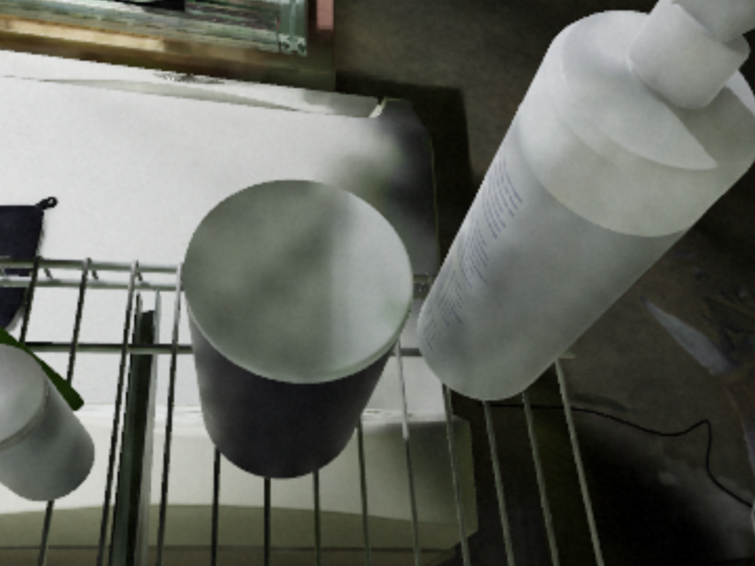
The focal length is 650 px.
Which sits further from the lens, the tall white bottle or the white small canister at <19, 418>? the white small canister
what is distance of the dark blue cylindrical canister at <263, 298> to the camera 228 mm
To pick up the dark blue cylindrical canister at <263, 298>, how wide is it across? 81 mm
